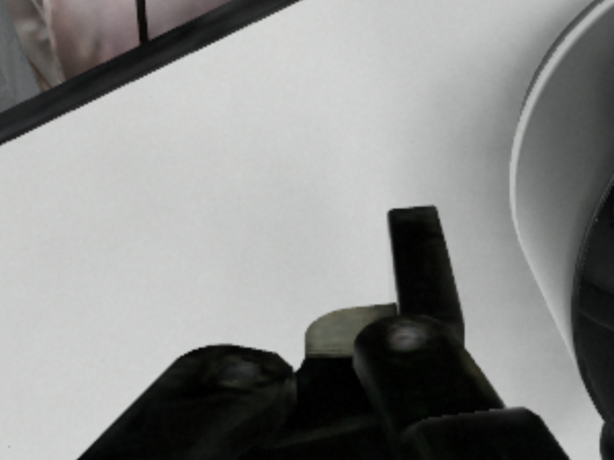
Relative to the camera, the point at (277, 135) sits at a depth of 318 millimeters.
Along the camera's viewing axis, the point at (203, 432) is 109 millimeters out.
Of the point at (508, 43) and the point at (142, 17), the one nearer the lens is the point at (508, 43).
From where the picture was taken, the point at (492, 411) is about 103 millimeters away.
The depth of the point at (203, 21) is 323 millimeters.
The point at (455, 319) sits 133 millimeters from the camera.
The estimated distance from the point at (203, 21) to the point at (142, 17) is 193 millimeters.
